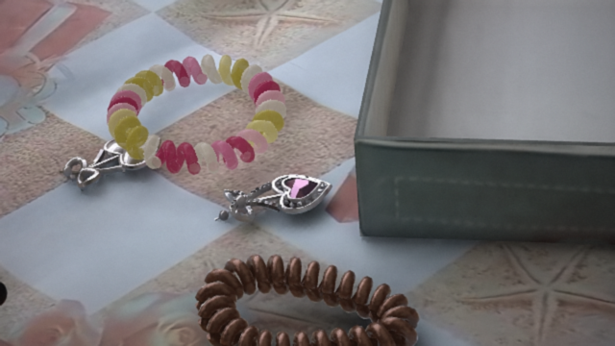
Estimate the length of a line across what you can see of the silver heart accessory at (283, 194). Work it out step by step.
Physical span ≈ 3.5 cm
Edges: (229, 204), (331, 187)
Span in the image = √((331 − 229)² + (204 − 187)²) = 103 px
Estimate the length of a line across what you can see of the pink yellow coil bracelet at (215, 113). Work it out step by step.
Physical span ≈ 6.3 cm
Edges: (107, 124), (285, 106)
Span in the image = √((285 − 107)² + (124 − 106)²) = 179 px
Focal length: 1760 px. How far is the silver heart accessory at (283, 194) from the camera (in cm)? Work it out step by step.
Depth = focal length × physical span ÷ span in the image = 1760 × 3.5 ÷ 103 = 59.8 cm
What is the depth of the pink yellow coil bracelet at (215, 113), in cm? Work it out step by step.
Depth = focal length × physical span ÷ span in the image = 1760 × 6.3 ÷ 179 = 61.9 cm
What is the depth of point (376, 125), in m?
0.582
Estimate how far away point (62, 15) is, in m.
0.691
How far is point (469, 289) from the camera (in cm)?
54.1
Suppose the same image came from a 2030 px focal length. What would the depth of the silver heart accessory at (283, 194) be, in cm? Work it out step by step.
Depth = focal length × physical span ÷ span in the image = 2030 × 3.5 ÷ 103 = 69.0 cm
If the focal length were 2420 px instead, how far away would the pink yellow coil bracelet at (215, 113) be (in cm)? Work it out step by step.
Depth = focal length × physical span ÷ span in the image = 2420 × 6.3 ÷ 179 = 85.2 cm
